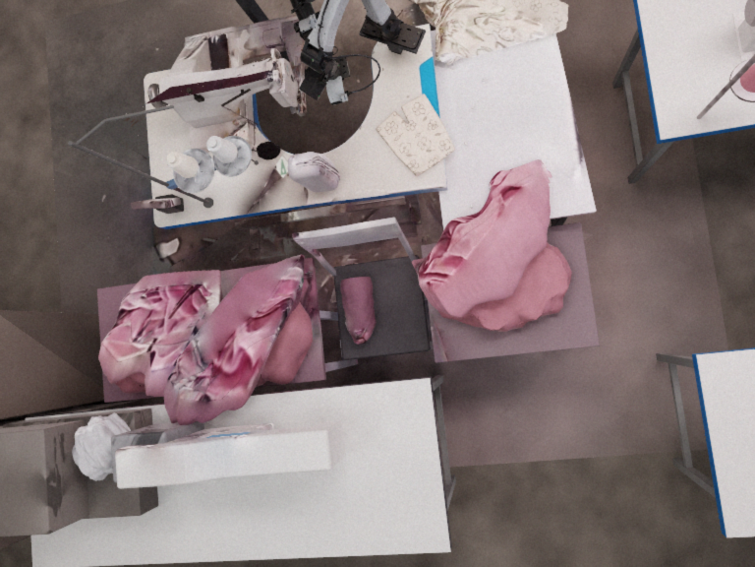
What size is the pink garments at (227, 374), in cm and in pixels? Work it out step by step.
Actual span ~ 44.9 cm
Edge pixels: (212, 419), (254, 294)
Apparent span = sqrt((254 - 212)**2 + (419 - 294)**2) = 132 px
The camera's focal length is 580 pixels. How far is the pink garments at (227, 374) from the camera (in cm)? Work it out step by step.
Distance from the camera = focal length * actual span / apparent span = 580 * 44.9 / 132 = 197.3 cm
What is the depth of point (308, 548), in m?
1.970
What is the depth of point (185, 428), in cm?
195.0
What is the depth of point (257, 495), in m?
2.021
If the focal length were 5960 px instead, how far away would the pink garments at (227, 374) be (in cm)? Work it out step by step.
Distance from the camera = focal length * actual span / apparent span = 5960 * 44.9 / 132 = 2027.3 cm
